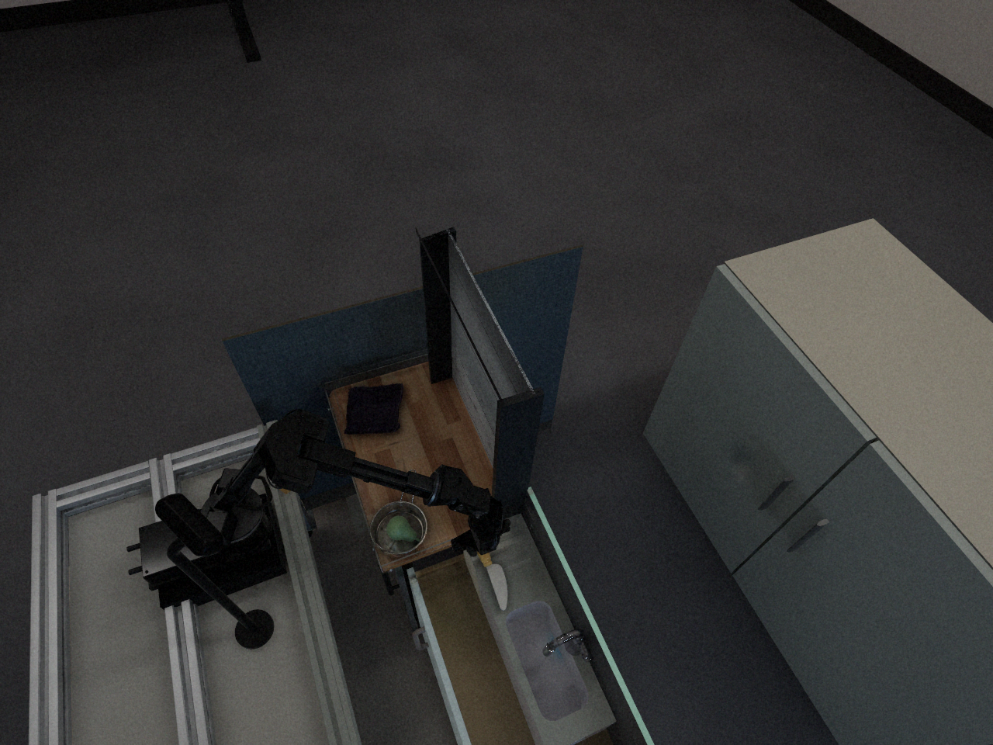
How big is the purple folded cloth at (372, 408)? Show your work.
Real size ≈ 10.2 cm
Edges: (346, 410), (398, 407)
Size in the image = √((398 - 346)² + (410 - 407)²) = 52 px
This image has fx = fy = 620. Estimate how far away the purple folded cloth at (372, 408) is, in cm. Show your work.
Distance from the camera = focal length × real size / size in the image = 620 × 10.2 / 52 = 121.6 cm
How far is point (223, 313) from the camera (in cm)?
203.2
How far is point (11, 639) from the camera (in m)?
1.43
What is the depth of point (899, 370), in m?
1.09
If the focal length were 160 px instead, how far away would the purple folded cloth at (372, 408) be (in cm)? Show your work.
Distance from the camera = focal length × real size / size in the image = 160 × 10.2 / 52 = 31.4 cm
